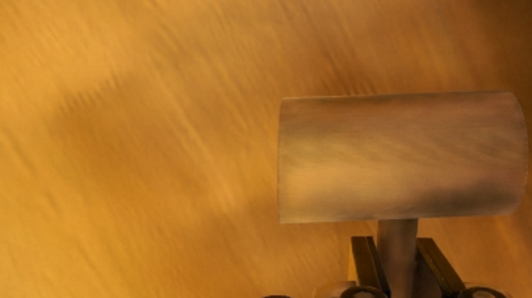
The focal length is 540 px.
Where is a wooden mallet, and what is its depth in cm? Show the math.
Location: (430, 139)
Edges: (278, 218), (514, 210)
Apparent size = sqrt((514 - 278)**2 + (218 - 210)**2) = 236 px
True size ~ 6.2 cm
Distance = focal length * true size / apparent size = 540 * 6.2 / 236 = 14.2 cm
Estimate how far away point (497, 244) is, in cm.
24.3
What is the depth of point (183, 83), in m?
0.22
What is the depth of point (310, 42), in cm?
21.7
